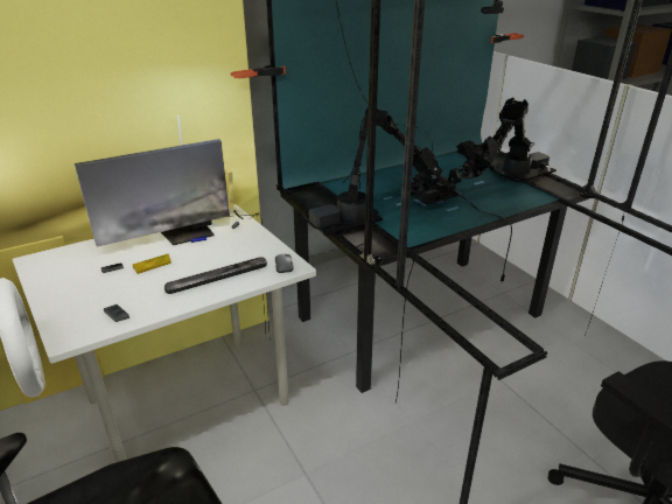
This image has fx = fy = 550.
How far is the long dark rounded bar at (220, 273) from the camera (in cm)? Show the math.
Real span ~ 37.2 cm
Opposite edges: (164, 289), (267, 260)
Apparent span = sqrt((267 - 164)**2 + (289 - 260)**2) = 107 px
Depth = focal length * real span / apparent span = 550 * 37.2 / 107 = 191.2 cm
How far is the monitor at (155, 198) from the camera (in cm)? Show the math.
Real span ~ 51.7 cm
Opposite edges: (86, 210), (226, 187)
Apparent span = sqrt((226 - 86)**2 + (210 - 187)**2) = 142 px
Depth = focal length * real span / apparent span = 550 * 51.7 / 142 = 200.2 cm
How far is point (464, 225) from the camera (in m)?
2.244
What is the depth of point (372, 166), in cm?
179.7
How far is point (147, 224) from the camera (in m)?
2.103
